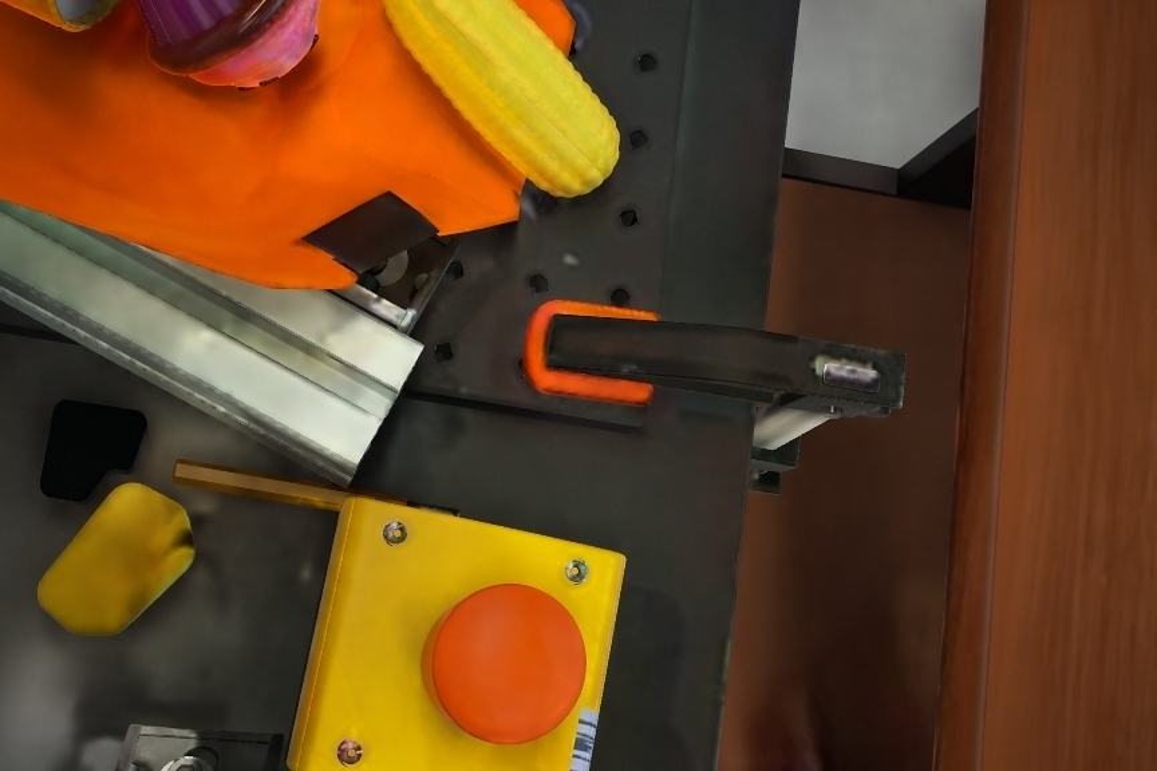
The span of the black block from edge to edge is 0.026 m.
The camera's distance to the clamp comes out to 0.468 m.
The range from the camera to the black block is 0.459 m.
